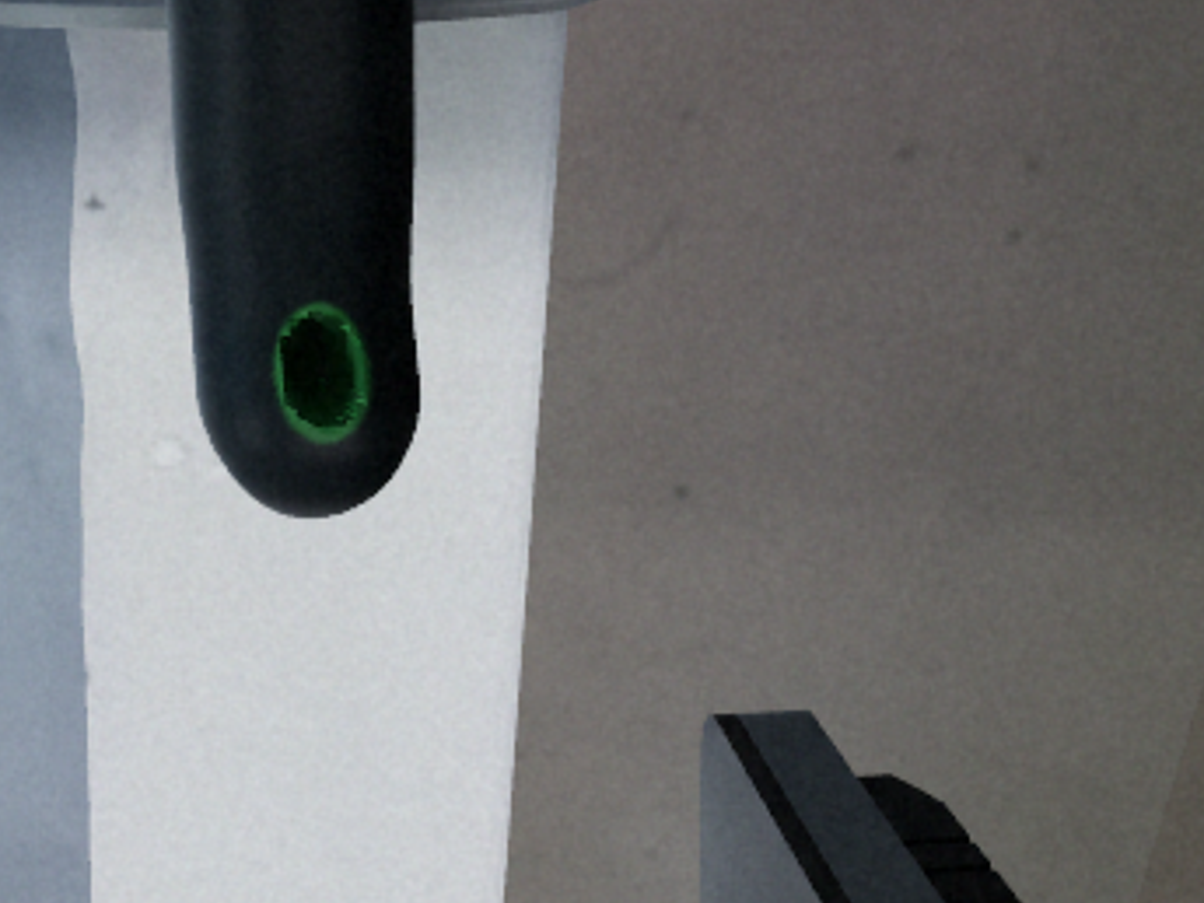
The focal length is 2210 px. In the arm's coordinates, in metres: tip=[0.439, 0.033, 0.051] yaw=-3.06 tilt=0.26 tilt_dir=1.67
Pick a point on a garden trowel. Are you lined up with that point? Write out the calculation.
Garden trowel: at (271, 327)
Spot straight below the gripper: (270, 315)
Error right in the picture ≈ 0.000 m
Error up in the picture ≈ -0.001 m
Picture right, in the arm's axes = (cos(yaw), sin(yaw)) = (cos(-3.06), sin(-3.06)) = (-0.997, -0.082)
Picture up, in the arm's axes = (-sin(yaw), cos(yaw)) = (0.082, -0.997)
Move = error right × picture right + error up × picture up = 0.000 × (-0.997, -0.082) + (-0.001) × (0.082, -0.997) = (0.000, 0.001) m
New position = tip + move = (0.439, 0.033) + (0.000, 0.001) = (0.439, 0.034) m
Length of the move = √(0.000² + 0.001²) = 0.001 m
Lined up (within 0.02 m)? 0.001 < 0.02, so yes
